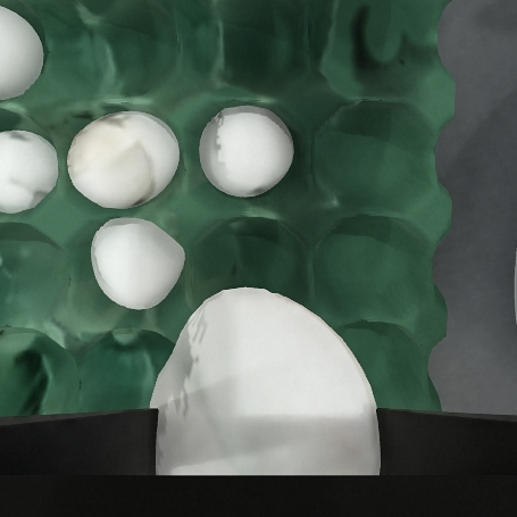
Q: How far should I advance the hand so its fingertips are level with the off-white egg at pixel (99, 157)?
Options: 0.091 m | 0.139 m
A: 0.139 m
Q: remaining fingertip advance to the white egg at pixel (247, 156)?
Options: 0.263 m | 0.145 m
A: 0.145 m
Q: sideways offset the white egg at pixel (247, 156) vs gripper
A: left by 0.005 m
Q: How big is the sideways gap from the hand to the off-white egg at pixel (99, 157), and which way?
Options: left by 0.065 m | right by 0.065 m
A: left by 0.065 m
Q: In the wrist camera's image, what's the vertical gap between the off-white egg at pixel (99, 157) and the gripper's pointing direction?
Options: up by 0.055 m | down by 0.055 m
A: up by 0.055 m
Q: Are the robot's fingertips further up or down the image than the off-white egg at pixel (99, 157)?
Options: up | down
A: down
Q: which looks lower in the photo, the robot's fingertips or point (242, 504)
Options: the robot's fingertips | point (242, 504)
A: point (242, 504)
